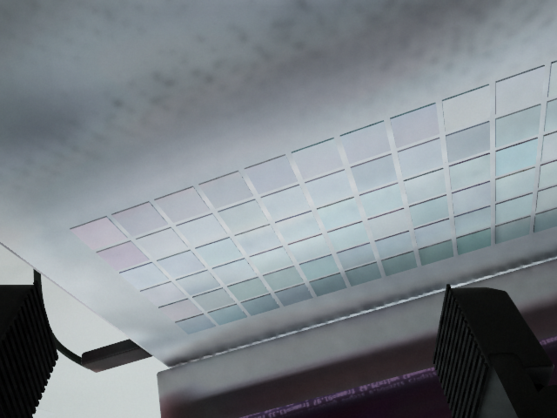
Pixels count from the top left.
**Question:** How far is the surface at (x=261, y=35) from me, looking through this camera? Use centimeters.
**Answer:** 16.0 centimeters

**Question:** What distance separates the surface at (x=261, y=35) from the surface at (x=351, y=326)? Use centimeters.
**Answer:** 18.7 centimeters

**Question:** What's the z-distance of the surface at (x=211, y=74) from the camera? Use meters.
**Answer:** 0.168 meters

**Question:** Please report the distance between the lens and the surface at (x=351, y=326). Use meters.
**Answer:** 0.302 meters

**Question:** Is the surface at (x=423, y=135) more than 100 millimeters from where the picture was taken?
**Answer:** Yes

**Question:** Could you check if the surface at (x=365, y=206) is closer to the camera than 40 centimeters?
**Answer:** Yes

